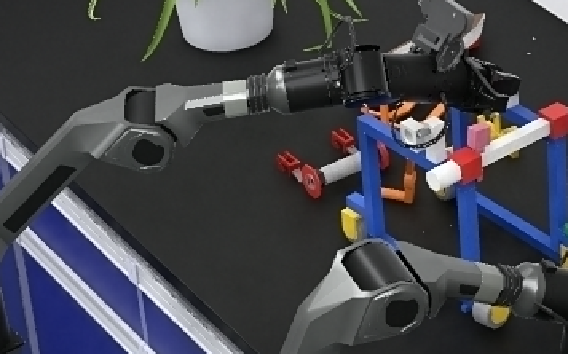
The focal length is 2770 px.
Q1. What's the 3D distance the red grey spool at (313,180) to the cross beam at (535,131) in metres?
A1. Estimated: 0.40 m.

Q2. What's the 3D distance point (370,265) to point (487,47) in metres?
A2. Estimated: 1.13 m.

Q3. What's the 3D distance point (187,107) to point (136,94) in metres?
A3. Estimated: 0.08 m.

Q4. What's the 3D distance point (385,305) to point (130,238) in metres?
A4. Estimated: 0.85 m.

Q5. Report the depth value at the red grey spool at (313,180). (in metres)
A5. Depth: 3.51 m.

